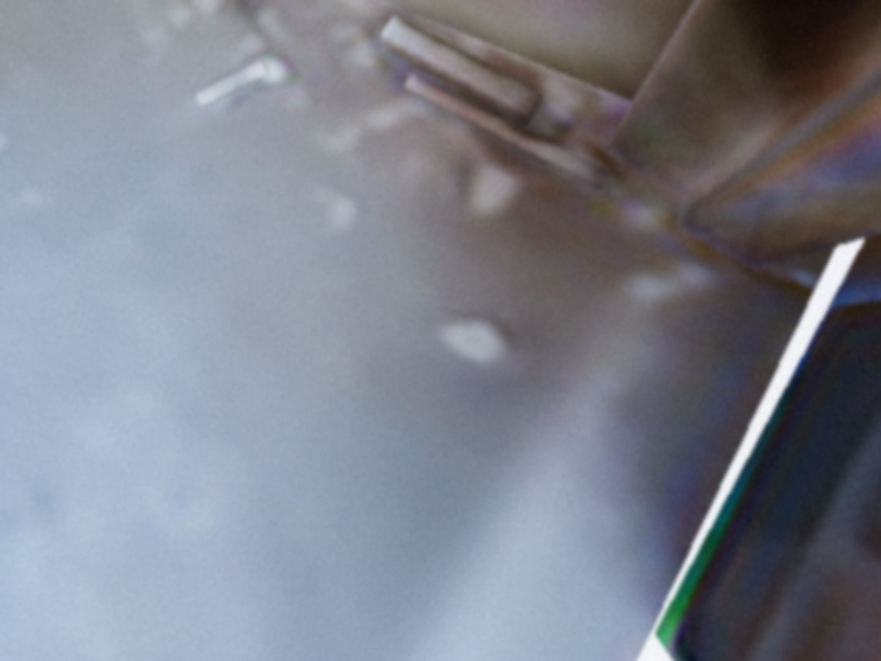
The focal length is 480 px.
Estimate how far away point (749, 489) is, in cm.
23.2
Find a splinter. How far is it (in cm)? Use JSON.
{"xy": [557, 159], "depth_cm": 25.3}
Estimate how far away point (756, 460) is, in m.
0.24
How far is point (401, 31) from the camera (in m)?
0.27
